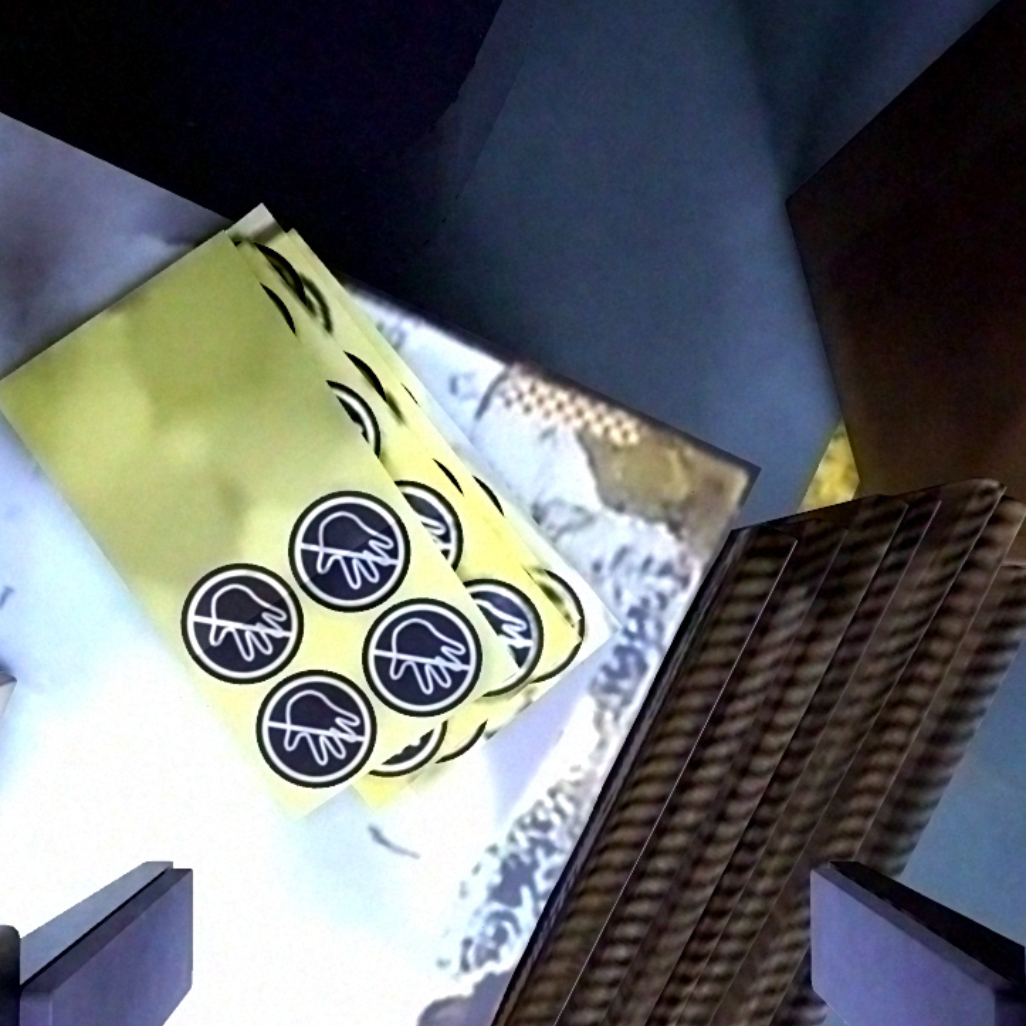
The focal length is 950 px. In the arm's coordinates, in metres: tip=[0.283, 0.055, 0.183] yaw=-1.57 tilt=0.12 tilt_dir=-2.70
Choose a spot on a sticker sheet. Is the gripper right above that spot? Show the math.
Sticker sheet: at (454, 520)
Where the gripper would land: (452, 704)
Offset right in the image ~ 0.001 m
Offset up in the image ~ 0.061 m
Image right, in the arm's axes = (cos(yaw), sin(yaw)) = (cos(-1.57), sin(-1.57)) = (0.001, -1.000)
Image up, in the arm's axes = (-sin(yaw), cos(yaw)) = (1.000, 0.001)
Move = offset right * image right + offset up * image up = 0.001 * (0.001, -1.000) + 0.061 * (1.000, 0.001) = (0.061, -0.001) m
New position = tip + move = (0.283, 0.055) + (0.061, -0.001) = (0.344, 0.054) m
Distance to move = sqrt(0.061**2 + (-0.001)**2) = 0.061 m
Lined up (within 0.02 m)? 0.061 >= 0.02, so no
